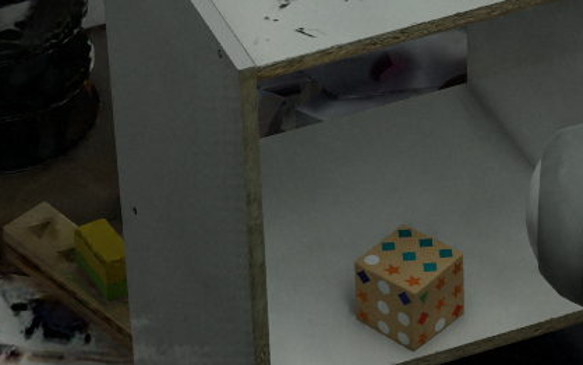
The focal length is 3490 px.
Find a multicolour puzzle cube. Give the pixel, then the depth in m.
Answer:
(430, 300), 2.532 m

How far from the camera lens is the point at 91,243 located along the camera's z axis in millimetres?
3113

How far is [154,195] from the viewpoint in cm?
263.4

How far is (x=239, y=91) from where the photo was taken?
2.33m

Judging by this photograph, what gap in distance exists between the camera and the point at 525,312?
2.58 m

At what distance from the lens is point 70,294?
10.360 ft

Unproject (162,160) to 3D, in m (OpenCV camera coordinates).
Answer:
(-0.095, -0.016, 2.582)

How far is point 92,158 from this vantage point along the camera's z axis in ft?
11.05

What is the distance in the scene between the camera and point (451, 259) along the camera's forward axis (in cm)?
253.8

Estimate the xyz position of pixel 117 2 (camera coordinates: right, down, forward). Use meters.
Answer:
(-0.128, -0.134, 2.583)

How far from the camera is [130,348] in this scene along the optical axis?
122.42 inches
